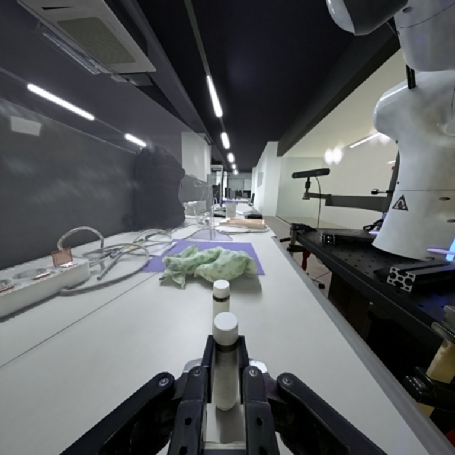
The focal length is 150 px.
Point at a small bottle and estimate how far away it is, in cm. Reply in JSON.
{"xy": [230, 384], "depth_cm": 12.4}
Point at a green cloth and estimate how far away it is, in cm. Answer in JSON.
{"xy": [199, 264], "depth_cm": 34.7}
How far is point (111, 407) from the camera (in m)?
0.14
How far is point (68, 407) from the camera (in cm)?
13.5
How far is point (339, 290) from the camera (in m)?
0.42
